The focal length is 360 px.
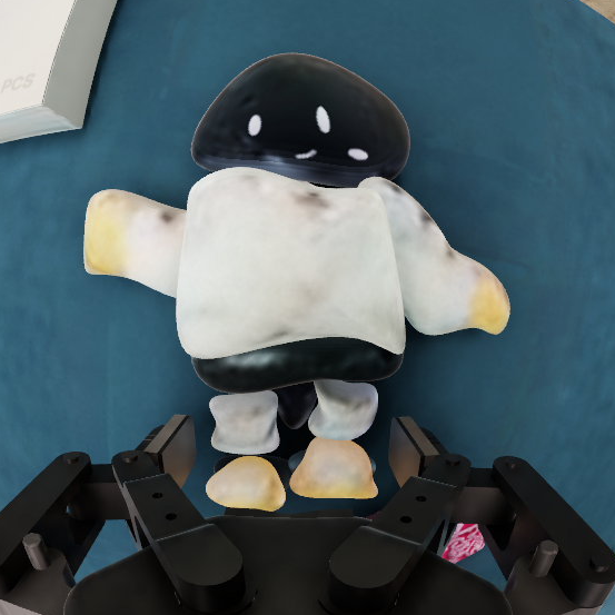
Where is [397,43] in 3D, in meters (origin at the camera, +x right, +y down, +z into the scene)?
(0.048, -0.137, 0.151)

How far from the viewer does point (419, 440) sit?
11.4 cm

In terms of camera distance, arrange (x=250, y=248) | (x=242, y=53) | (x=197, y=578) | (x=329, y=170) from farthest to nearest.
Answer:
1. (x=242, y=53)
2. (x=329, y=170)
3. (x=250, y=248)
4. (x=197, y=578)

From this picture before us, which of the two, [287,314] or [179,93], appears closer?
[287,314]

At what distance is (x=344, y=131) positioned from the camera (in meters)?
0.116

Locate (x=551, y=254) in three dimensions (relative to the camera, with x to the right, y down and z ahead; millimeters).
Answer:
(133, -30, 166)

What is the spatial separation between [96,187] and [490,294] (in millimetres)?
186

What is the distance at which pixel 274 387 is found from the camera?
0.426ft

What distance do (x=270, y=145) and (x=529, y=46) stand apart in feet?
0.602

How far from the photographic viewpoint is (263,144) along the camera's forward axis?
0.389 feet

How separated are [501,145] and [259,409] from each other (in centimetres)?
17.5

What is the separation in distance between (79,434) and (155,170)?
5.86 inches

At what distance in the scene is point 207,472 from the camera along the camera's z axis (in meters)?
0.173

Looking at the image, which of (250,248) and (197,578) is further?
(250,248)

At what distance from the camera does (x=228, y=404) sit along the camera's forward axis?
141mm

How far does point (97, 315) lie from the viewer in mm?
162

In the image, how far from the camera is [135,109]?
151 millimetres

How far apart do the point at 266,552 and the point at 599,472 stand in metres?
0.264

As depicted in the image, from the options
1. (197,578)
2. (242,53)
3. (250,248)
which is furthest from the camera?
(242,53)

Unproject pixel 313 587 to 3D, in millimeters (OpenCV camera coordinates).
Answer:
(1, 50, 52)

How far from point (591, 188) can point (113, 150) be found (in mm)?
266

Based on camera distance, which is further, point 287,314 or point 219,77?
point 219,77

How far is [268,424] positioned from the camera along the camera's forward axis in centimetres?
14.1
